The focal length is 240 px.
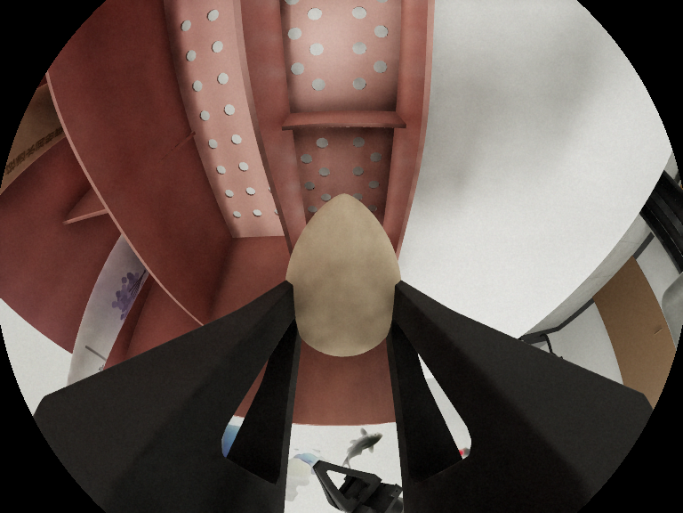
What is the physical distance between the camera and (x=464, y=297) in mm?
223

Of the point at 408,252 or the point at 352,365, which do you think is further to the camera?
the point at 408,252

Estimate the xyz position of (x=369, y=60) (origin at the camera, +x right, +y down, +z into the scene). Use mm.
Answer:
(12, -81, 76)

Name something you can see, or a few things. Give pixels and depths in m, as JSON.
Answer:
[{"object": "beige makeup sponge", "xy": [331, 260], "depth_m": 0.058}]

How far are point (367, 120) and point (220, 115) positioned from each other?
0.229ft

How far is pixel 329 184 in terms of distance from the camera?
12.5 cm

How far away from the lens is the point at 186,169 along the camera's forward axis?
0.095 meters

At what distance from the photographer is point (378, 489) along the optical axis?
21.3cm

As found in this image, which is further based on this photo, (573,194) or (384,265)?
(573,194)

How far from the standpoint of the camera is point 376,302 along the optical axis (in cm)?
6.2

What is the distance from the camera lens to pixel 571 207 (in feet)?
0.421

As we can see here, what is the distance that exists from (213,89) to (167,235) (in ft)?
0.228

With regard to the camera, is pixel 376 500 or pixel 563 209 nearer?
pixel 563 209

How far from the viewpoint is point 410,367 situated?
61 mm

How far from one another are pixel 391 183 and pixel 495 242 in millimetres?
109

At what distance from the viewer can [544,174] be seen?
11.1 centimetres

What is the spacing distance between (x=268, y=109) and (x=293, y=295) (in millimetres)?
60

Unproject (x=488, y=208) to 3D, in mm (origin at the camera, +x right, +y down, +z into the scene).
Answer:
(98, -32, 137)
